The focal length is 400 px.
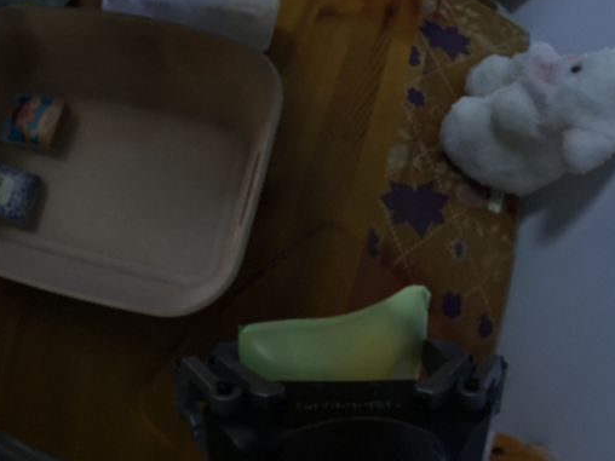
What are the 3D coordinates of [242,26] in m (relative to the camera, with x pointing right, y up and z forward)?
(-0.064, 0.201, 0.349)

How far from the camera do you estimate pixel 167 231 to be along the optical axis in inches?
13.94

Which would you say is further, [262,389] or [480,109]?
[480,109]

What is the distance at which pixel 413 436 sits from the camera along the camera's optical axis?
0.262 ft

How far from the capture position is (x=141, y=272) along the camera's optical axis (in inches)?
13.47

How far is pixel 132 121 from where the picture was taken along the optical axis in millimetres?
360

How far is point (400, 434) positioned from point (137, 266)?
1.048ft

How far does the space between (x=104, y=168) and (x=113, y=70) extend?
9.5cm

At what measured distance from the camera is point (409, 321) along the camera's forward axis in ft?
0.613

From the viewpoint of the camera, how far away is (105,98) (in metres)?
0.356

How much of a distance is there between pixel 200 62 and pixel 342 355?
25.7 centimetres

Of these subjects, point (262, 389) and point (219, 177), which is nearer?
point (262, 389)

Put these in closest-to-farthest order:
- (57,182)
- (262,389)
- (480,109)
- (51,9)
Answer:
1. (262,389)
2. (51,9)
3. (57,182)
4. (480,109)

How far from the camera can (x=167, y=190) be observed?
359mm

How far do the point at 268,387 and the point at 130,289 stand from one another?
20.1cm

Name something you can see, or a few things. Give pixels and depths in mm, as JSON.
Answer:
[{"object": "colourful pocket tissue pack", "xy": [33, 115], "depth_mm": 312}, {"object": "white plush lamb", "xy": [564, 99], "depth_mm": 303}, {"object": "beige storage basket", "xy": [159, 184], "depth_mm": 358}]

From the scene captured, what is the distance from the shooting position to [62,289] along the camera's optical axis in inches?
8.61

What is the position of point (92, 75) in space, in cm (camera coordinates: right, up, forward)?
(-20.8, 15.3, 32.6)
